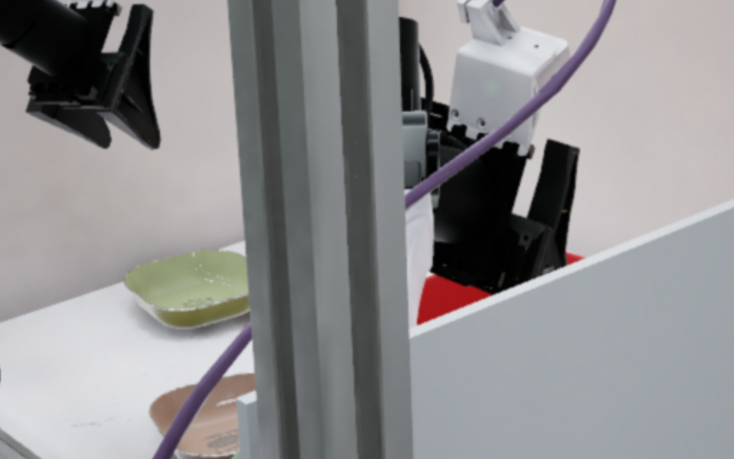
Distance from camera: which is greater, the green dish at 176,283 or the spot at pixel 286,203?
Looks like the green dish at 176,283.

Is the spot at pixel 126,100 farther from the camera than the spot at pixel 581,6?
no

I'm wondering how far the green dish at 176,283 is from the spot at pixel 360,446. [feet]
They're about 4.7 feet apart.

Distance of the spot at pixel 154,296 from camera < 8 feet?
yes

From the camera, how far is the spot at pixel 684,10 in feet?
That's 5.5 feet.

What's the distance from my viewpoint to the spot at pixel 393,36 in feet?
1.3 feet or so.

